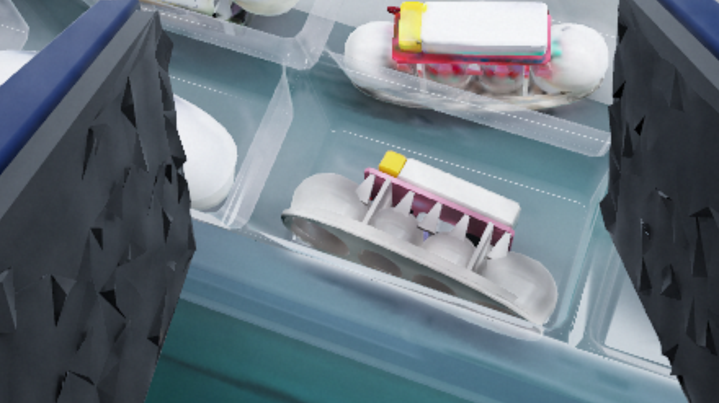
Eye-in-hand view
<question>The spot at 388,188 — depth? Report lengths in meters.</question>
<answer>0.197</answer>
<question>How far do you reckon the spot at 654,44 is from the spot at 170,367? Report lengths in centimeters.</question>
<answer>16.6</answer>
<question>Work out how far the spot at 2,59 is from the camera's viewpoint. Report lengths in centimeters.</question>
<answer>19.3</answer>
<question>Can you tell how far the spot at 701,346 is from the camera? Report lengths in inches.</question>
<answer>2.6</answer>
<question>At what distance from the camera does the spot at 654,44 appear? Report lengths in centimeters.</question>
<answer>7.4</answer>
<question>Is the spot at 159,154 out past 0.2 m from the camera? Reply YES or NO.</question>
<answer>NO</answer>
